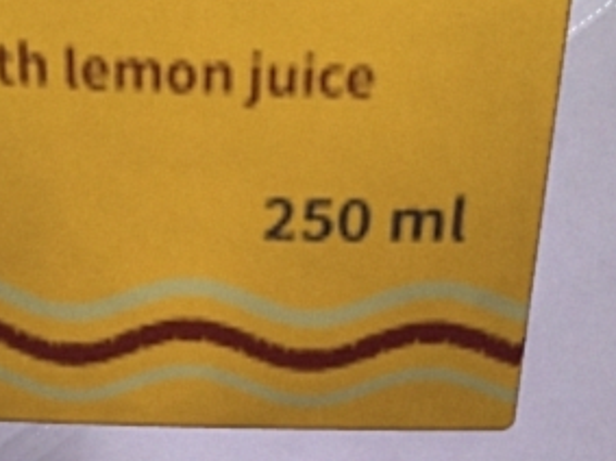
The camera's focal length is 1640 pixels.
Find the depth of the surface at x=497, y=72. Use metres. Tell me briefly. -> I'd estimate 0.126 meters.
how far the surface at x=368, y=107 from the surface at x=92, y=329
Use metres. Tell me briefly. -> Looks like 0.029 meters.
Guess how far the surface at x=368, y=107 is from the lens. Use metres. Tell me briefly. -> That's 0.126 meters.
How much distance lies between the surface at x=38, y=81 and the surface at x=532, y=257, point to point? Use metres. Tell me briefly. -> That's roughly 0.042 meters.
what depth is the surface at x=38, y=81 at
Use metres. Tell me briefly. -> About 0.124 meters.
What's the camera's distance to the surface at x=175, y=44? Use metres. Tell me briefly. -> I'd say 0.123 meters.
